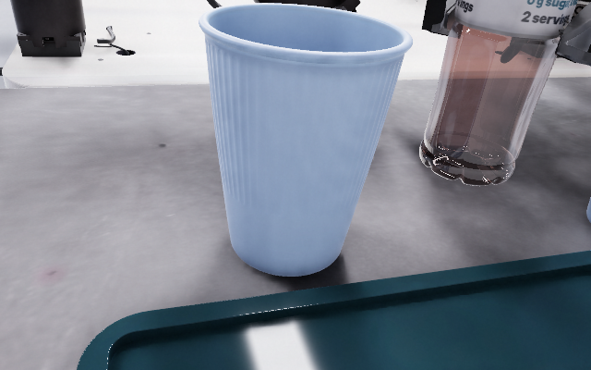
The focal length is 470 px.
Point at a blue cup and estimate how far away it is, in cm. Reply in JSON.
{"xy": [280, 151], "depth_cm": 17.3}
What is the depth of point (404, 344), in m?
0.183
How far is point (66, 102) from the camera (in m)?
0.368
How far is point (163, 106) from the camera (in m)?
0.377
